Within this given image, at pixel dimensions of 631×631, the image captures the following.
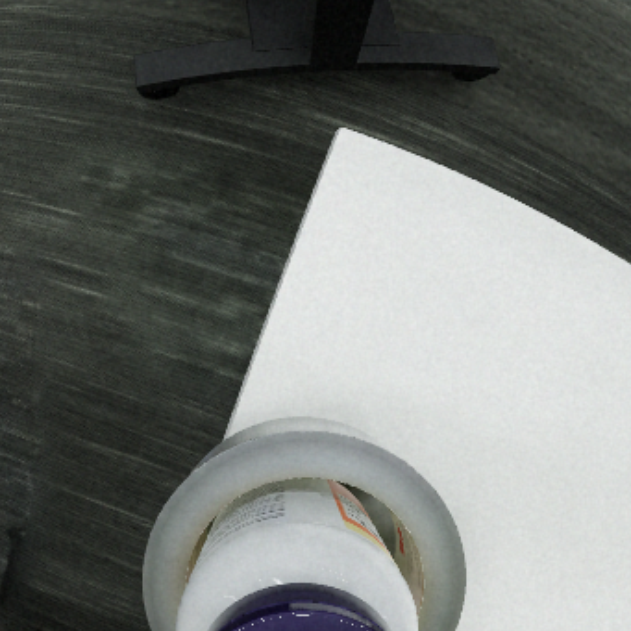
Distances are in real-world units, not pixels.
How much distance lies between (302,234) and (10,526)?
97.3cm

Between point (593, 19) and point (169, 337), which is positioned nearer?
point (169, 337)

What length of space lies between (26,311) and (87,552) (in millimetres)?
466

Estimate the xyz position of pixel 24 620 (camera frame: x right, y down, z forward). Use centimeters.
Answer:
(-58.4, 58.0, 85.2)

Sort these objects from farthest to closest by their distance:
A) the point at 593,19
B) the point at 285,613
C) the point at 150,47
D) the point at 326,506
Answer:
the point at 593,19 > the point at 150,47 > the point at 326,506 > the point at 285,613

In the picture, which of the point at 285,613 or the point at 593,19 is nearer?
the point at 285,613

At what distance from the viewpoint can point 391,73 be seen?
1.00m

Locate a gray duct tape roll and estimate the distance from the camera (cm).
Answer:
(239,474), 15.2 cm

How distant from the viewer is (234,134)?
0.97 m

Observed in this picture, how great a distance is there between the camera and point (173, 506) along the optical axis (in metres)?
0.15

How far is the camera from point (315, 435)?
154 millimetres

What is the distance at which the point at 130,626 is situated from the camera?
86.7cm

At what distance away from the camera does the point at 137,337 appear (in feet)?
3.03

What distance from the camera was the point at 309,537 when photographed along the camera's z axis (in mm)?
118

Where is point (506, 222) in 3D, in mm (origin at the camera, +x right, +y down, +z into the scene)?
(77, -40, 214)

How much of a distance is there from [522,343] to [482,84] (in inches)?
38.20

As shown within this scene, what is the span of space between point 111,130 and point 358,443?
0.98 metres

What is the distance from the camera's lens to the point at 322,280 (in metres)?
0.21
